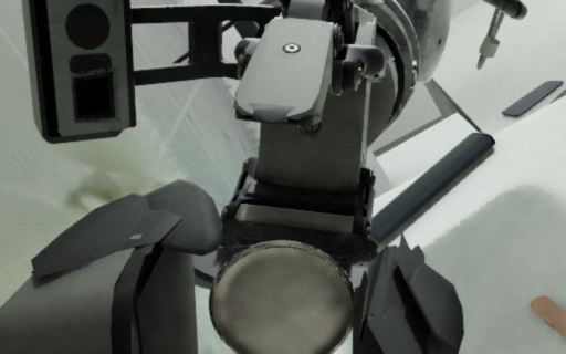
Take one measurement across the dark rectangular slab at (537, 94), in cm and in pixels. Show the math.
True span: about 12.3 cm
Edge pixels: (508, 116), (557, 80)
Apparent span = sqrt((557 - 508)^2 + (116 - 80)^2) = 61 px
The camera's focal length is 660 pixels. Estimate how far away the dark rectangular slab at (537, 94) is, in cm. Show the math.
Distance = focal length * true span / apparent span = 660 * 12.3 / 61 = 133.1 cm
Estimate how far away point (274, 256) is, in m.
0.131
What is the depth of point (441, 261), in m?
0.511
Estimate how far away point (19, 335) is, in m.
0.082
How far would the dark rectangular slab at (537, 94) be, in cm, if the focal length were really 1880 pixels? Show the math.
Distance = focal length * true span / apparent span = 1880 * 12.3 / 61 = 379.1 cm
